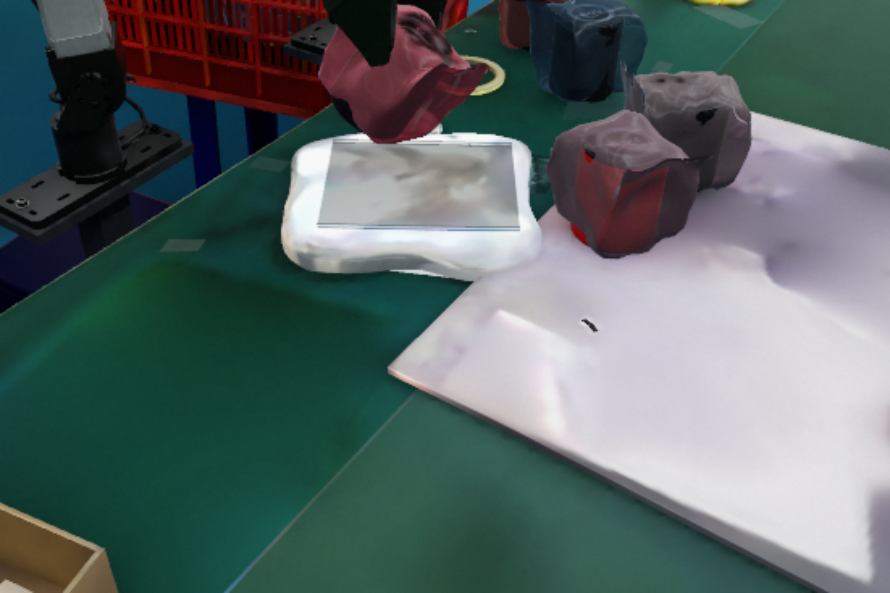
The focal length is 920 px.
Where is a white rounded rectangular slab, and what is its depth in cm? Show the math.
Location: (457, 197)
Opposite edges: (325, 181), (516, 185)
Size in pixels = sqrt((516 - 325)**2 + (185 - 181)**2) = 191 px
Real size ~ 19.3 cm
Depth = focal length * real size / size in pixels = 920 * 19.3 / 191 = 93.0 cm
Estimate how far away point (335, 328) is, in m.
0.796
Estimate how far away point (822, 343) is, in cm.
76.2
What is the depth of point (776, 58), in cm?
120.5
